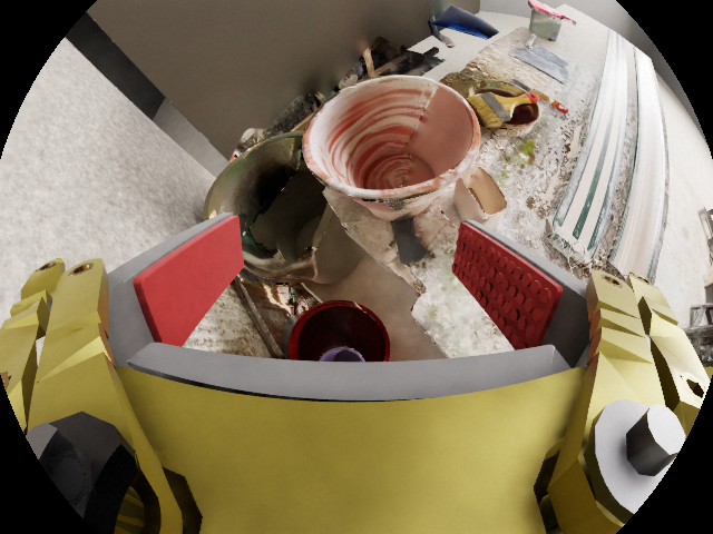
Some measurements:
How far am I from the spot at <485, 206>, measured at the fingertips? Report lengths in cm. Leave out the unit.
42.4
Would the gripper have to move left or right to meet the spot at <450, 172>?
right
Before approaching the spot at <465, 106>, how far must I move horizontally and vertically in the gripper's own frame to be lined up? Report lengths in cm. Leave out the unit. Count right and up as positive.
17.9, 12.9
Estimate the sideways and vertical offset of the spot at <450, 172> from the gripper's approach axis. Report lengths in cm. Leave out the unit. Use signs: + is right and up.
12.5, 2.1
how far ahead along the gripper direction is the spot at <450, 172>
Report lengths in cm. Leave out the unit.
19.4
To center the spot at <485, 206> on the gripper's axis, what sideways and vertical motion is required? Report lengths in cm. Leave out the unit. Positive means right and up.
26.2, -3.9
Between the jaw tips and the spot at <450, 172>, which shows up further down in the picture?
The jaw tips.
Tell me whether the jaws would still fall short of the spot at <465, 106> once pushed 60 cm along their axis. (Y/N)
N.
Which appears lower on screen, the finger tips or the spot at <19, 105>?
The finger tips.
